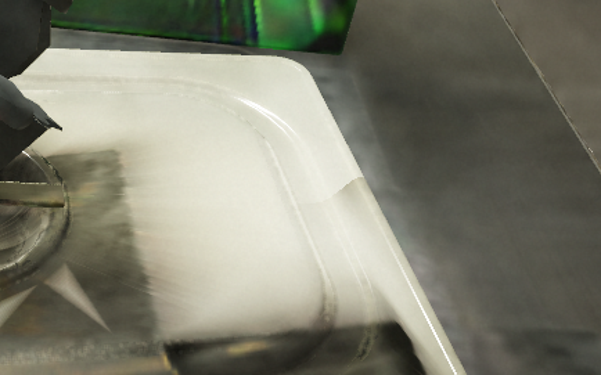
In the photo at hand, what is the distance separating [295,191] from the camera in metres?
0.294

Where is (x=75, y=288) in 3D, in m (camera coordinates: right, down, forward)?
(-0.055, 0.025, 0.232)

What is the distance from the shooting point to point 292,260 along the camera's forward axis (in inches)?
10.18

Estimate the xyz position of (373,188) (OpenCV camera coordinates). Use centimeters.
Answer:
(2.4, 0.1, 33.2)

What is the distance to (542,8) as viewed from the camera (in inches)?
18.73

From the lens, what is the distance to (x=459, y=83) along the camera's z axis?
0.402m

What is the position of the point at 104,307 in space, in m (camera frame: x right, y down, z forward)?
(-0.047, 0.029, 0.229)

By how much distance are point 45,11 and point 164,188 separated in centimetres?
6.0

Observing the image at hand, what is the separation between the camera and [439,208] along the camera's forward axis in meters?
0.332

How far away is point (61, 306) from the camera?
0.743ft

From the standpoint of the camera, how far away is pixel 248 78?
1.099 ft

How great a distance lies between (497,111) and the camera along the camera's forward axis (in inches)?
15.40

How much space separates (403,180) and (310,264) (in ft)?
0.296

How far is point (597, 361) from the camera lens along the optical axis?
0.289m
